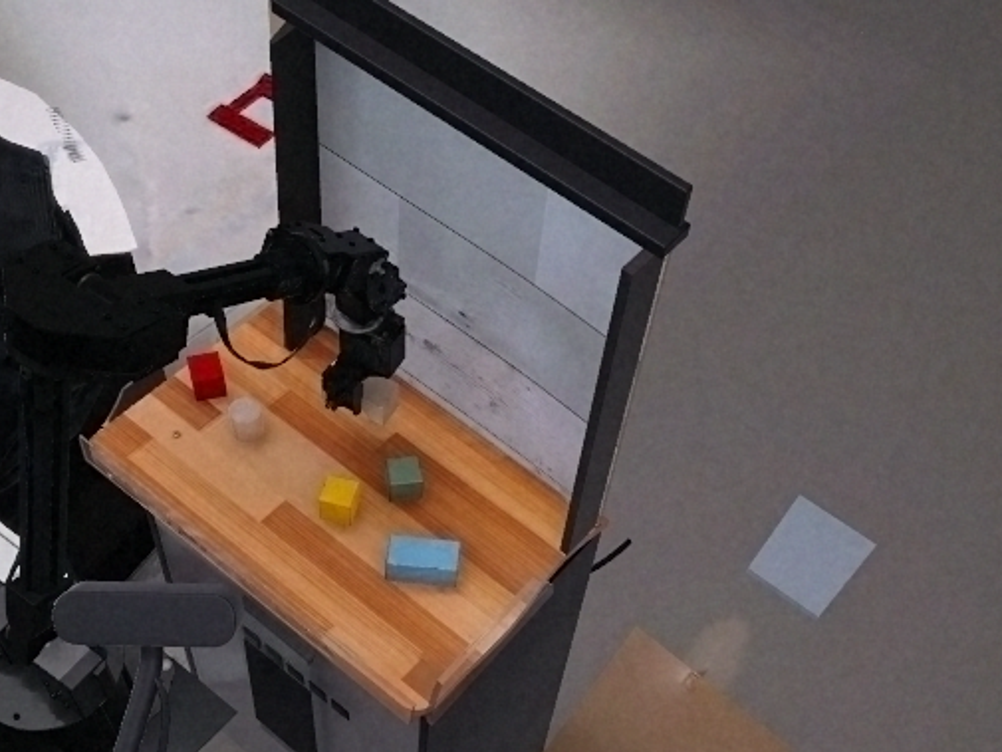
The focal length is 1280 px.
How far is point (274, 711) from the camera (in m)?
1.30
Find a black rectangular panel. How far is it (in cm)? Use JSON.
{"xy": [294, 715], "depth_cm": 125.7}
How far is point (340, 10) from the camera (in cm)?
91.8
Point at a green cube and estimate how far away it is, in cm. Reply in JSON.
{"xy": [397, 471], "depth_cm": 111.2}
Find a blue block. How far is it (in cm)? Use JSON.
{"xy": [425, 570], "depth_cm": 106.4}
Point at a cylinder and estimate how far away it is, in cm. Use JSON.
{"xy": [241, 419], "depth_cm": 112.5}
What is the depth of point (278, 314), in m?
1.24
